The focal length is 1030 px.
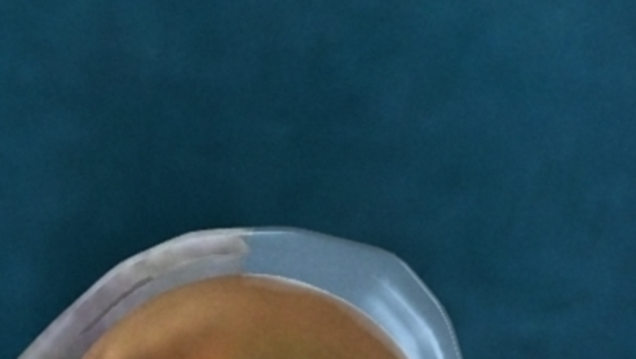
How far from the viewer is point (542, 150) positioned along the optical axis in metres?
0.244

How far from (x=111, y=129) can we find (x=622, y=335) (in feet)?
0.434

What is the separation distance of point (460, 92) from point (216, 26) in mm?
58

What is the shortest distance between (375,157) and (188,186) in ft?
0.146

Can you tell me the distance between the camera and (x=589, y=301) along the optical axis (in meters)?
0.253

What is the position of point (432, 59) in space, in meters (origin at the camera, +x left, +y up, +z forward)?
(-0.026, 0.027, 0.237)

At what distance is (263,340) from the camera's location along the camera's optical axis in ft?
0.578

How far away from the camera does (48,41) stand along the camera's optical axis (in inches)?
9.02

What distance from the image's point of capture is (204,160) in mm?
238

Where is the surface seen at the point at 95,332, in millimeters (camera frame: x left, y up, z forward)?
(44, -30, 200)

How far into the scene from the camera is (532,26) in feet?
0.778

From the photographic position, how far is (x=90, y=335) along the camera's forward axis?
0.200m

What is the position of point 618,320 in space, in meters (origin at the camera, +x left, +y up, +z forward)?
(-0.072, -0.034, 0.255)

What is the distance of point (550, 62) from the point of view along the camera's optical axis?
23.9cm

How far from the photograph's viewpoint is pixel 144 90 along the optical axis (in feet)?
0.765

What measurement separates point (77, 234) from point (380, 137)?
2.94 inches

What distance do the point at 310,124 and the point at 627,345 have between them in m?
0.094
